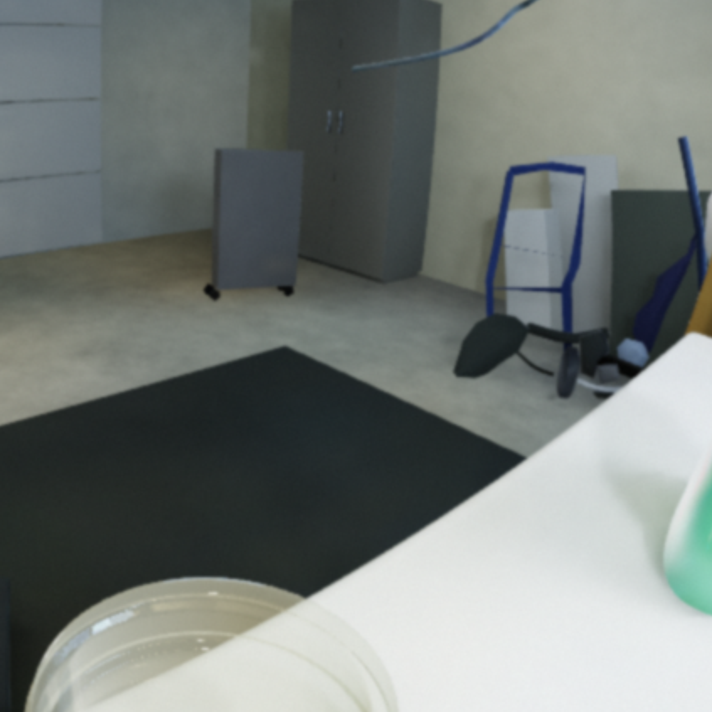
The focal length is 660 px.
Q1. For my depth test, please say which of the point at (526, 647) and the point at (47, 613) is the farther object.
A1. point at (47, 613)

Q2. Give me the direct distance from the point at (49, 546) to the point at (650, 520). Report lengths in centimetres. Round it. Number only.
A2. 159

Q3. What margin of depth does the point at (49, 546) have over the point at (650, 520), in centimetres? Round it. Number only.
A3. 123

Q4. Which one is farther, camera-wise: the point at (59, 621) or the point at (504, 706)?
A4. point at (59, 621)

